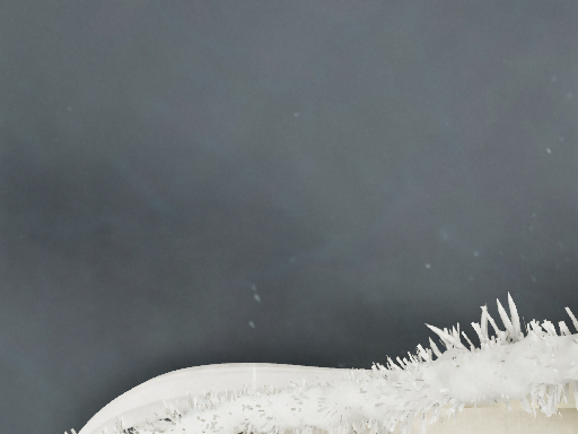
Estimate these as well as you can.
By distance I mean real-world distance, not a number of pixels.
The spot at (273, 40) is how far from the spot at (324, 300)?
Answer:
about 93 millimetres
Find the depth of the spot at (417, 371).
Answer:
about 74 millimetres
Estimate how far the spot at (417, 371) lies from the spot at (525, 367) in the physical scene.
Answer:
about 16 millimetres
Camera distance of the spot at (81, 188)?
Answer:
about 158 millimetres
what's the gap in depth from the spot at (525, 367) to the spot at (226, 184)
Answer:
about 97 millimetres
What is the distance between the camera and the spot at (303, 90)?
Answer:
about 169 millimetres
Depth of the spot at (324, 300) from the viewer?
Answer:
about 154 millimetres
Could you work out the distance between the spot at (81, 188) and the spot at (303, 90)?
Answer:
about 81 millimetres
